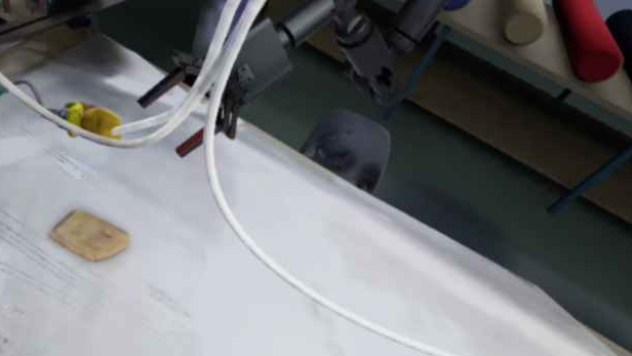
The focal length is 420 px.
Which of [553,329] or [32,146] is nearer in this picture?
[32,146]

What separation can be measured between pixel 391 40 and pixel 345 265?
50.0 cm

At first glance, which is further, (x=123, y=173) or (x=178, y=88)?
(x=178, y=88)

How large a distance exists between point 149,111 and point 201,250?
0.422m

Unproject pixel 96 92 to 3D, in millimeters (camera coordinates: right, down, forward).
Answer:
(-563, -218, 995)

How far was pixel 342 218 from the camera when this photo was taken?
1065mm

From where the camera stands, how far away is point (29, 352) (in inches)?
23.61

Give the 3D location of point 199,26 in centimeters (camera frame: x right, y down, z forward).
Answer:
(-33.0, -42.6, 112.0)

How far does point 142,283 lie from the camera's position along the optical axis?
2.436ft

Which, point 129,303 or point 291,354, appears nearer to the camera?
point 129,303

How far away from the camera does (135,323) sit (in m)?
0.695

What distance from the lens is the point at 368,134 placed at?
1.613 m

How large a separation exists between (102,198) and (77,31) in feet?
2.033

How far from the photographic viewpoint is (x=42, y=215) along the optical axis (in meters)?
0.738

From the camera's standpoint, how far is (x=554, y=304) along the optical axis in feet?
3.870

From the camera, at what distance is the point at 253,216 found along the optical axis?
3.119 feet

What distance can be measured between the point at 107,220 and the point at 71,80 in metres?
0.441
